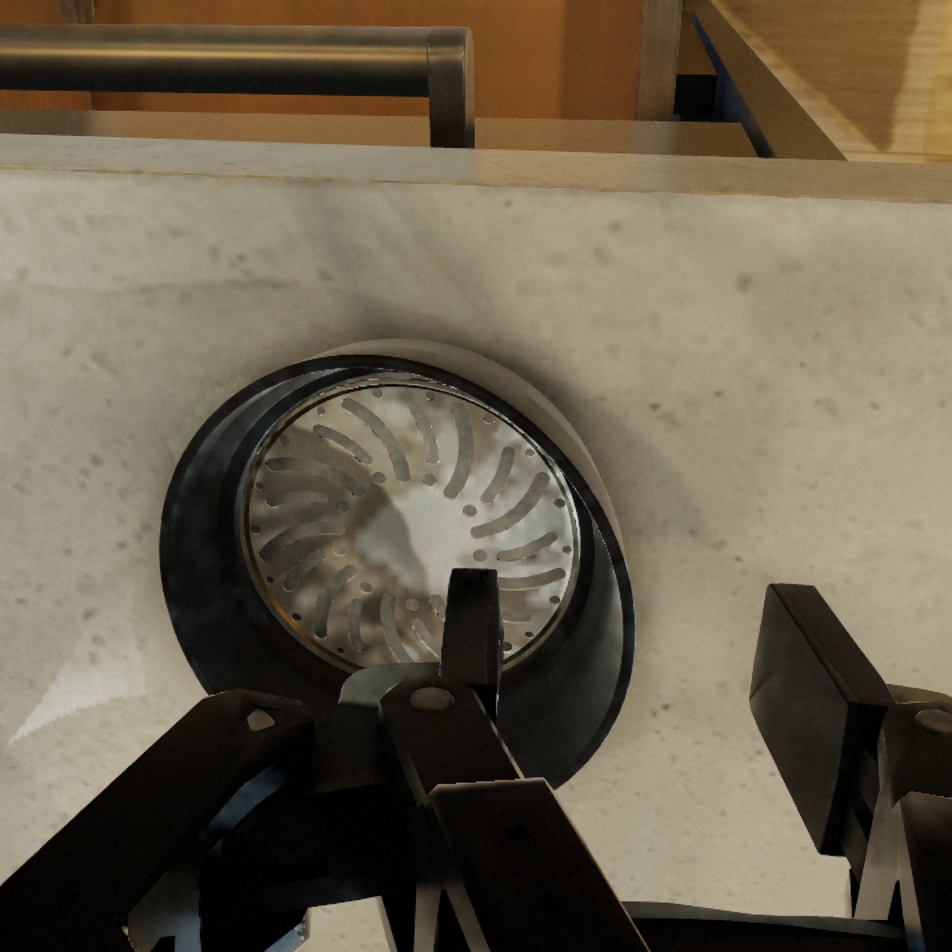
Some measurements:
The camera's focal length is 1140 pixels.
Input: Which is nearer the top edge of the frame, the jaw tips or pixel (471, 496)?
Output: Pixel (471, 496).
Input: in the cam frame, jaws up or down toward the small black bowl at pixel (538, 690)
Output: Down.
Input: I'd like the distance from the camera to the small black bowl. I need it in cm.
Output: 22.5 centimetres.
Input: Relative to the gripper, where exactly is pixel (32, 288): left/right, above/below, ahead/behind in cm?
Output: Left: 10.7 centimetres / up: 4.2 centimetres / forward: 6.2 centimetres.
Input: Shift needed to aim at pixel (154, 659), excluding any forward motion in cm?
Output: Left: 9.3 centimetres / down: 4.1 centimetres.
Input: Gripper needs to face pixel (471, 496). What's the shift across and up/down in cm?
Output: Left: 2.3 centimetres / up: 0.5 centimetres.
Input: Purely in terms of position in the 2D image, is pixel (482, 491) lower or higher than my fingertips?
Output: Higher.
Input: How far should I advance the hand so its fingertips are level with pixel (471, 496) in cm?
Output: 4.8 centimetres.
